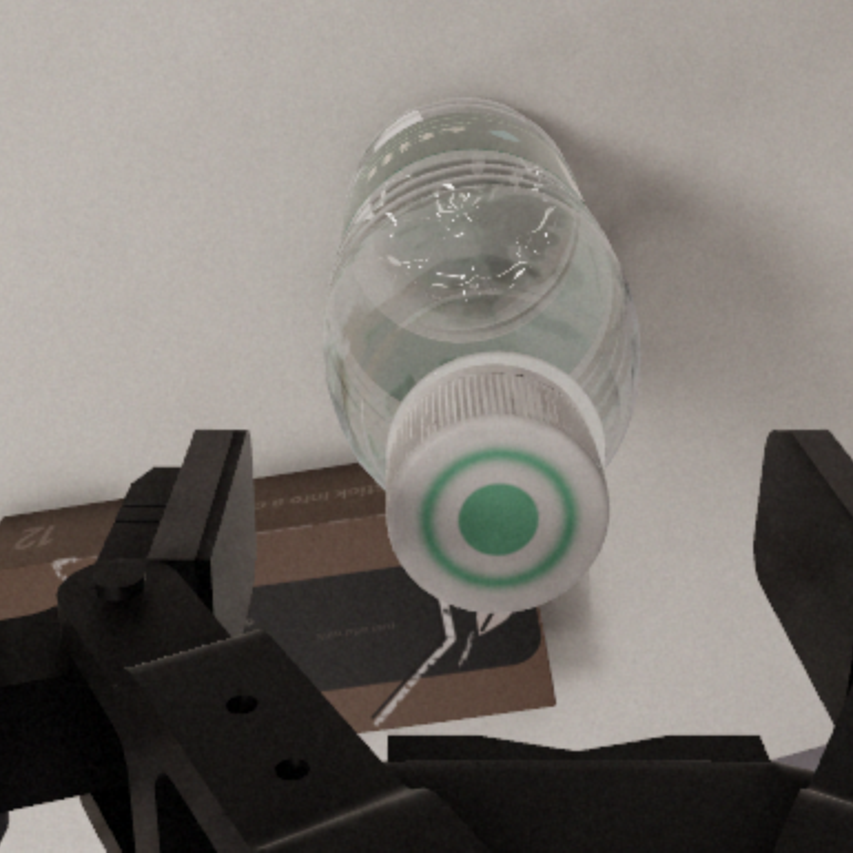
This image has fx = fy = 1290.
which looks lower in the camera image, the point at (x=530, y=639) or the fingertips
The point at (x=530, y=639).
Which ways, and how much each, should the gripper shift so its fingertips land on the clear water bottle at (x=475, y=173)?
0.000 metres to the left, 0.025 metres up and 0.083 metres forward.
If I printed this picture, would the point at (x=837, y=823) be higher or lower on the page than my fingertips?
Lower.
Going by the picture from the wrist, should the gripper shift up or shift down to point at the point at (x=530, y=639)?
Down.
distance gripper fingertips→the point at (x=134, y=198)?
Approximately 0.197 metres.
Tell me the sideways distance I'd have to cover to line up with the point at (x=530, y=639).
0.022 metres to the right.
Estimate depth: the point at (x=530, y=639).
Approximately 0.349 metres.
